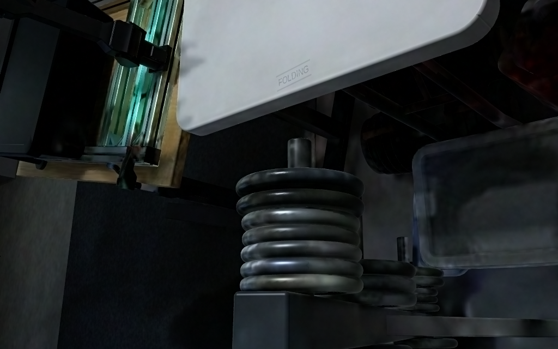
Give the 3D distance separating the weight plates located at (299, 265) and the barbell plate located at (406, 285). Reply in plain English. -> Straight-line distance, the weight plates located at (299, 265) to the barbell plate located at (406, 285): 26.7 cm.
What distance separates the barbell plate located at (406, 285) from the camera? Reply in plain English. -> From the viewpoint of this photo, the barbell plate located at (406, 285) is 69.7 cm away.
Please tell me the depth of the spot at (248, 188) as seen from the camera. Reply in plain English. -> By my estimate, the spot at (248, 188) is 52.7 cm from the camera.
Report the depth value at the weight plates located at (299, 265). Reply in plain English. -> The distance from the camera to the weight plates located at (299, 265) is 48.2 cm.
Estimate the real-world distance between the spot at (234, 218) and the spot at (231, 326). Reply in plain English. -> The spot at (231, 326) lies at a distance from the spot at (234, 218) of about 41.1 cm.
Depth comparison between the spot at (231, 326) and the spot at (489, 101): which is farther? Reply in plain English. -> For the spot at (231, 326) versus the spot at (489, 101), the deeper object is the spot at (231, 326).
For this image, determine the depth of the spot at (101, 36). Reply in plain English. -> The spot at (101, 36) lies at roughly 116.8 cm from the camera.
Tell me the distance from the viewpoint to the spot at (234, 218). Reply in plain English. -> The spot at (234, 218) appears at a camera distance of 202.7 cm.
